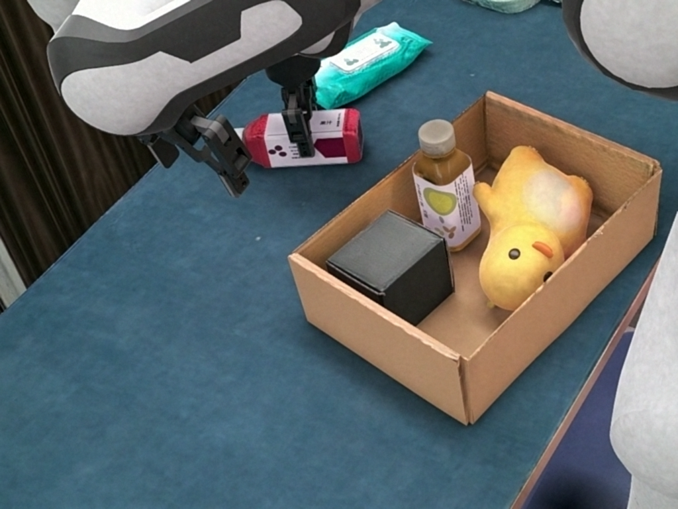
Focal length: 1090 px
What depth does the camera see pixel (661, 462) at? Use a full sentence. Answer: The distance from the camera to pixel (661, 462) is 2.3 ft.
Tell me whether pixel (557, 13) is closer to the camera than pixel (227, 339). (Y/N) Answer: N
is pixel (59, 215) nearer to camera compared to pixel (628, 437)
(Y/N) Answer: N
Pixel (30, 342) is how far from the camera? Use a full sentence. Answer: Relative to the camera, pixel (30, 342) sits at a depth of 4.5 ft.
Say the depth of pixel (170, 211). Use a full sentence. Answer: Pixel (170, 211) sits 4.9 ft from the camera.
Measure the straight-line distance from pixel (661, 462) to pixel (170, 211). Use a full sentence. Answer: Pixel (661, 462) and pixel (170, 211) sit about 3.1 ft from each other.
